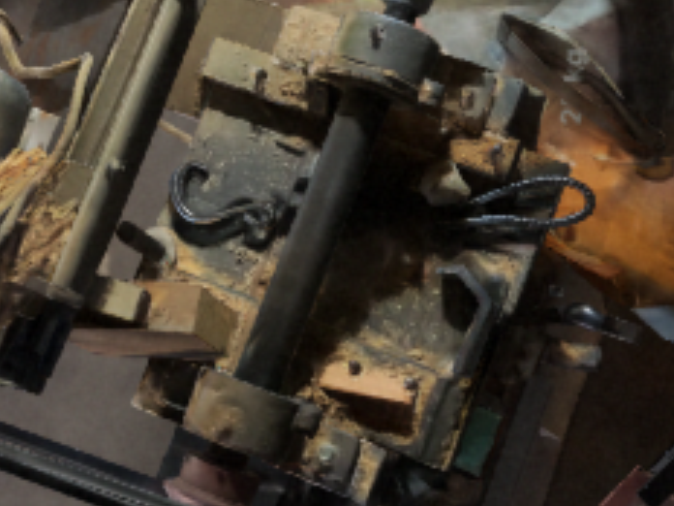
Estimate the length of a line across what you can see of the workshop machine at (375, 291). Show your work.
Actual size ≈ 42.2 cm
Edge pixels: (287, 472), (485, 67)
Size in the image = √((485 - 287)² + (472 - 67)²) = 451 px
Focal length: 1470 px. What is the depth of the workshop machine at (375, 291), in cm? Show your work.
Distance from the camera = focal length × actual size / size in the image = 1470 × 42.2 / 451 = 137.5 cm
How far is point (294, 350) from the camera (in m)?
1.344
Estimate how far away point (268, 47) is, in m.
1.539
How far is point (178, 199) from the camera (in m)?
1.461
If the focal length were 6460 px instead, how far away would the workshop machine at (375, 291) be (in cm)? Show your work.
Distance from the camera = focal length × actual size / size in the image = 6460 × 42.2 / 451 = 604.5 cm
